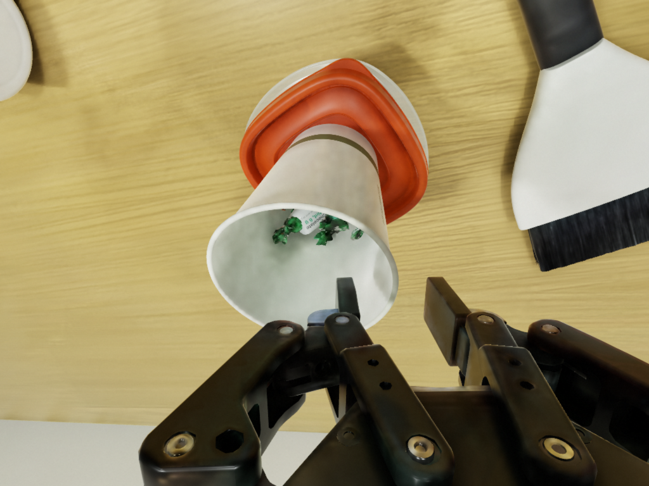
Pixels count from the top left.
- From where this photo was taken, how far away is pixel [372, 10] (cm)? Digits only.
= 26
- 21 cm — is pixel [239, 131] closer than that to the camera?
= no
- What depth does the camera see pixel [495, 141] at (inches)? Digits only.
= 12
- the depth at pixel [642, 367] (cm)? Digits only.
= 10
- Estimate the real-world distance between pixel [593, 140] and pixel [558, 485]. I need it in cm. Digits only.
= 27
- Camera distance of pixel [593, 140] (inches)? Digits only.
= 10
